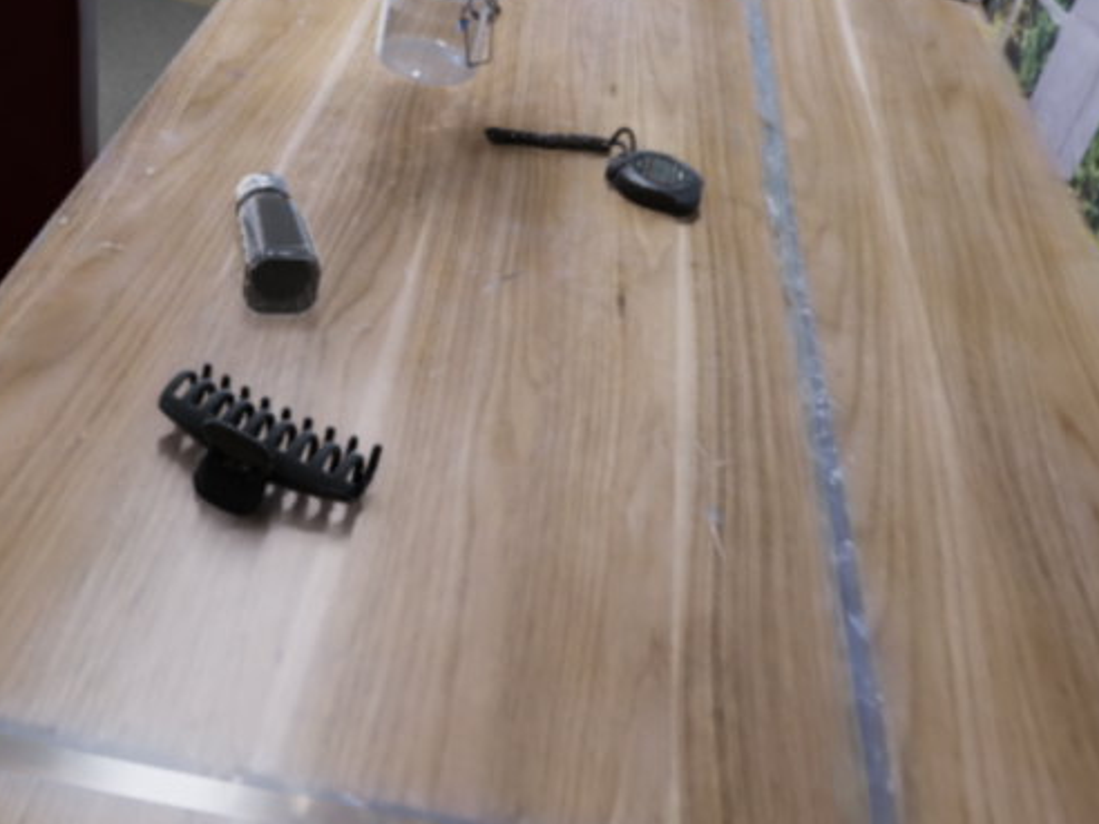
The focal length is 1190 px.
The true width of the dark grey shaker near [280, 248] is 47 mm.
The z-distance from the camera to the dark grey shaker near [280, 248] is 663 mm.
